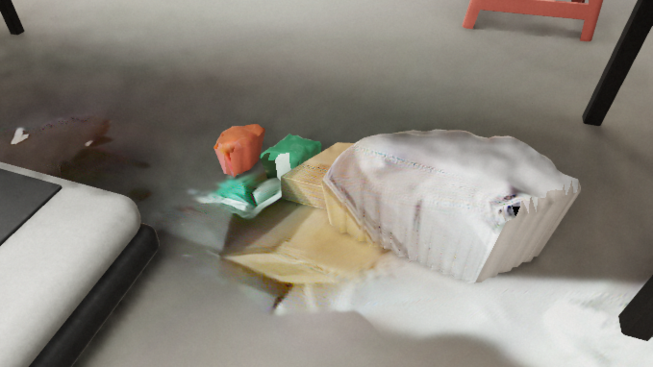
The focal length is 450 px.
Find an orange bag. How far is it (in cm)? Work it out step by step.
Pixel: (235, 156)
Edges: (218, 159), (264, 136)
Size in the image = sqrt((264 - 218)^2 + (159 - 136)^2) = 51 px
Real size ≈ 12.4 cm
Depth = focal length * real size / size in the image = 450 * 12.4 / 51 = 109.4 cm
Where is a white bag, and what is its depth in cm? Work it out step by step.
Pixel: (469, 216)
Edges: (342, 152), (551, 234)
Size in the image = sqrt((551 - 342)^2 + (234 - 152)^2) = 225 px
Real size ≈ 39.6 cm
Depth = focal length * real size / size in the image = 450 * 39.6 / 225 = 79.2 cm
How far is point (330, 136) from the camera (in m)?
1.182
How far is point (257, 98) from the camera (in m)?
1.337
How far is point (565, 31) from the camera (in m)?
1.589
